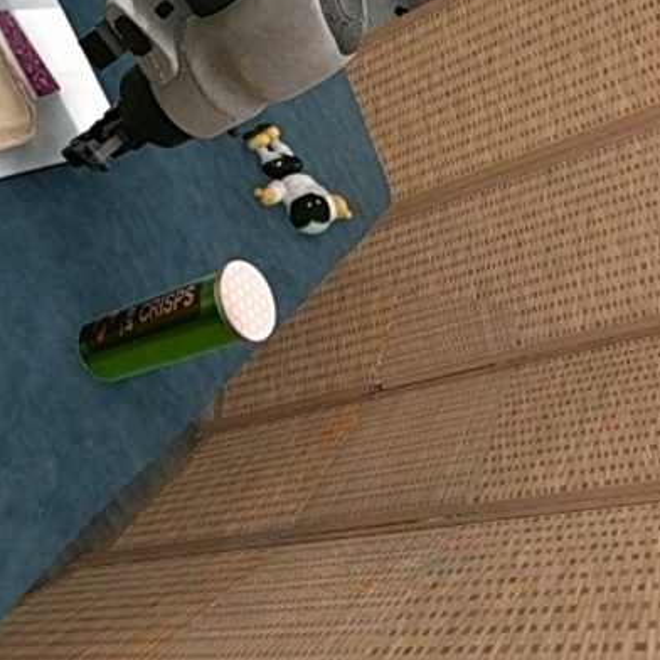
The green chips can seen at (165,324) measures 0.07 meters across.
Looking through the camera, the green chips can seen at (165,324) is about 0.64 meters away.
